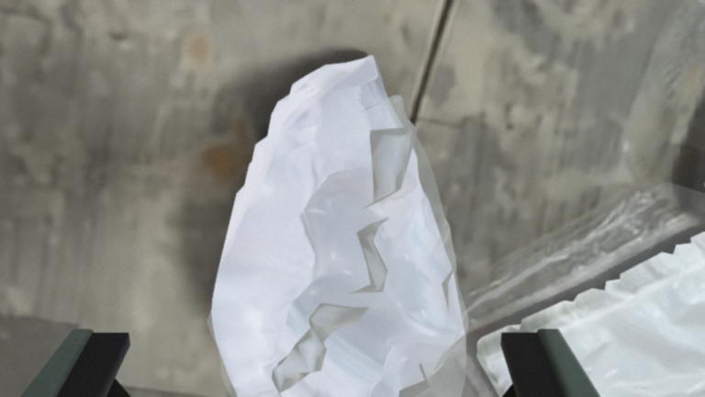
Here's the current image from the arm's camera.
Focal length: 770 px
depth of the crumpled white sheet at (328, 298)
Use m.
About 0.275 metres from the camera.
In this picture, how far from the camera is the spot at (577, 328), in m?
That's 0.392 metres.
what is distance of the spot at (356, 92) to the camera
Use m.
Maybe 0.318 metres.
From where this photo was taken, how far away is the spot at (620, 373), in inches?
Estimated at 16.1 inches.
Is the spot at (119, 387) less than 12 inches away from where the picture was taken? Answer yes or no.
Yes.
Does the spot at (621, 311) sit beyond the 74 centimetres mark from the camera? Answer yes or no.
No.
